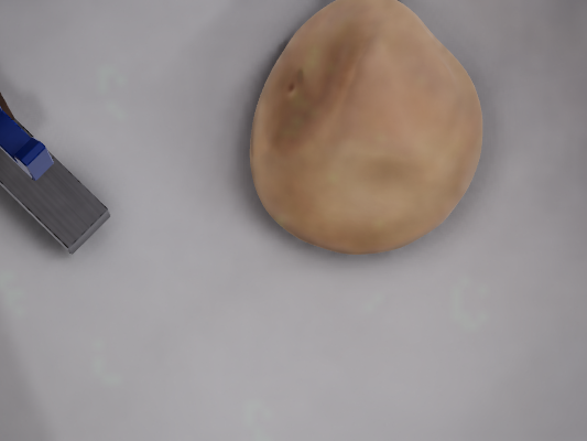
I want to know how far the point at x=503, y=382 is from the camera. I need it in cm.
68
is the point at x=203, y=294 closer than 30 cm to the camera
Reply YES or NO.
NO.
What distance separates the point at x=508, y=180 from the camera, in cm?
69
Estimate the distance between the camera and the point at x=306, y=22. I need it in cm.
68
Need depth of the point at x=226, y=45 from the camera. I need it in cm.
70
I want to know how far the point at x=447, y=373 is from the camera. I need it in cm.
68
